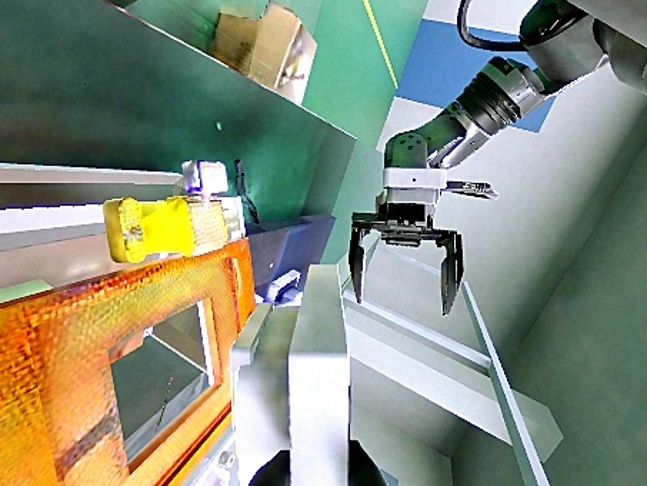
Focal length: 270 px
proximity winner the point at (312, 169) vs the point at (186, 157) ... point at (186, 157)
depth reading for the point at (83, 320) (centimeters) ... 10.2
the point at (76, 50) depth (from camera) (centimeters) ... 12.8
depth reading for the point at (297, 32) (centimeters) ... 105.0
